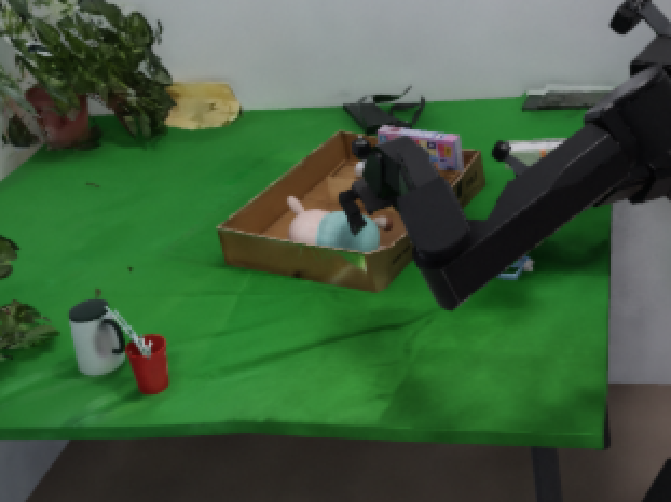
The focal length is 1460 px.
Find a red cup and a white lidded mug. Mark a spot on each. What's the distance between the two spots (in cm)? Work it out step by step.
Red cup: at (145, 375), depth ≈ 243.7 cm
White lidded mug: at (106, 352), depth ≈ 252.1 cm
Gap in the image plane ≈ 8.2 cm
Depth gap = 252.1 - 243.7 = 8.4 cm
Total distance = sqrt(gap in the image plane^2 + depth gap^2) = sqrt(8.2^2 + 8.4^2) = 11.7 cm
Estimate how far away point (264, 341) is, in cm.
255.1
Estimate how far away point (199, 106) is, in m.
3.53
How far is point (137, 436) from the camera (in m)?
2.39
